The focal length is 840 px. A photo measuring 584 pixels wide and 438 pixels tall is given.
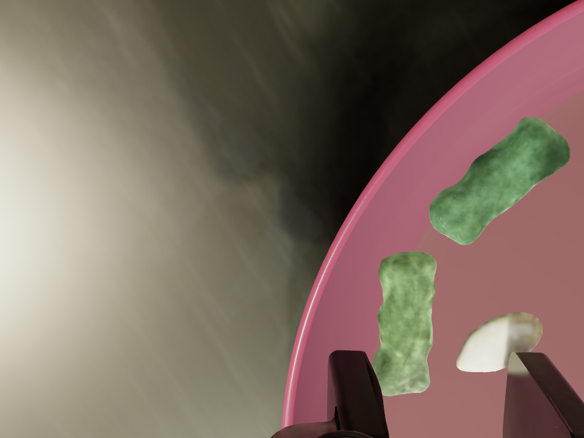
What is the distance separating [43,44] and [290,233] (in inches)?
2.43

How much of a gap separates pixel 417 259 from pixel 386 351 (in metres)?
0.02

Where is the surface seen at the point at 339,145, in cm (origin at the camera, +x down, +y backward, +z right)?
(-1.5, -16.8, 1.0)

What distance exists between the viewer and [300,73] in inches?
6.49

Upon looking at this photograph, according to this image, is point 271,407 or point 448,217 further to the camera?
point 271,407

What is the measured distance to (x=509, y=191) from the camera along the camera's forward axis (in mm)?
160

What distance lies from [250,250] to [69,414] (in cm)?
5.4

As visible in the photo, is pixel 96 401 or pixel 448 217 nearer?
pixel 448 217

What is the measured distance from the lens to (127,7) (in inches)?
6.36

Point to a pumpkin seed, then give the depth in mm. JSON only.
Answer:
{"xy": [498, 341], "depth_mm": 171}

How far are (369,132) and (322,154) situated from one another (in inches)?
0.41

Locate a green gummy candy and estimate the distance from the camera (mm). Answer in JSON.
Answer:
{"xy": [512, 172], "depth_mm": 158}

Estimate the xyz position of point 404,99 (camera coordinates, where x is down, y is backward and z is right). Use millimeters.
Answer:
(-24, -166, 22)

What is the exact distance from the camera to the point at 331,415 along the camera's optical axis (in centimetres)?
15.7

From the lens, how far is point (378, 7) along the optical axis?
16.2 centimetres

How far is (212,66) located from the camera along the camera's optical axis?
0.16 metres

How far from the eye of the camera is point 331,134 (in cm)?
16.8

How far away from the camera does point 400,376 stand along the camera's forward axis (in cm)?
16.7

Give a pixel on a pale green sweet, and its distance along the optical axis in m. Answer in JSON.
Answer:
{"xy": [407, 331], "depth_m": 0.163}
